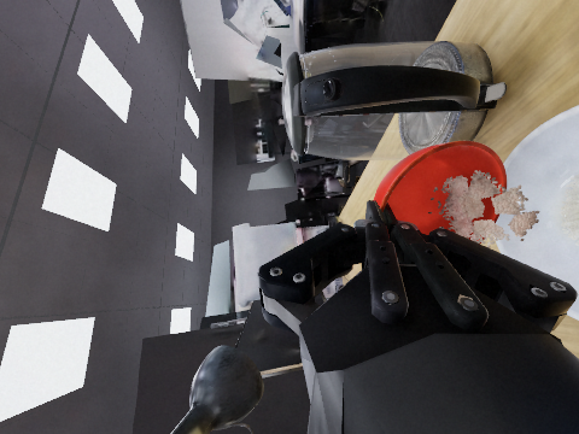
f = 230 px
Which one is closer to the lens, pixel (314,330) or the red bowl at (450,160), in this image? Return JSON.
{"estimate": "pixel (314,330)"}
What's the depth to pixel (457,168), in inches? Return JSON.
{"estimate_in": 7}
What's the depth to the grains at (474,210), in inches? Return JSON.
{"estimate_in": 6}
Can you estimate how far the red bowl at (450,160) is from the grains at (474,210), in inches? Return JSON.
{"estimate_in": 2}
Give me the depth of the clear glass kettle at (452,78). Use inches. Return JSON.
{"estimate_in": 7}
